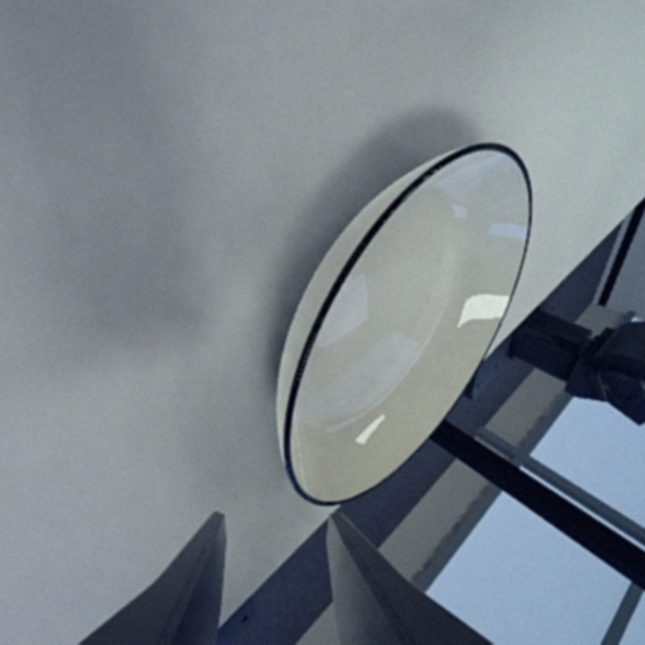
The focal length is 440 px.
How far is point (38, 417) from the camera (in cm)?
12.8
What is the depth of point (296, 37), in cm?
13.4
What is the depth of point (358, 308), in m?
0.201
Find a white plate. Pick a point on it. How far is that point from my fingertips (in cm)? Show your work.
Where the fingertips would meet: at (277, 524), depth ≈ 10.7 cm
White plate: at (417, 292), depth ≈ 23.3 cm
Forward = object depth - fingertip depth = 23.3 - 10.7 = 12.6 cm
Right of the fingertips ≈ 7.7 cm
Down from the fingertips ≈ -5.3 cm
Distance = sqrt(forward^2 + right^2 + down^2) = sqrt(12.6^2 + 7.7^2 + (-5.3)^2) = 15.7 cm
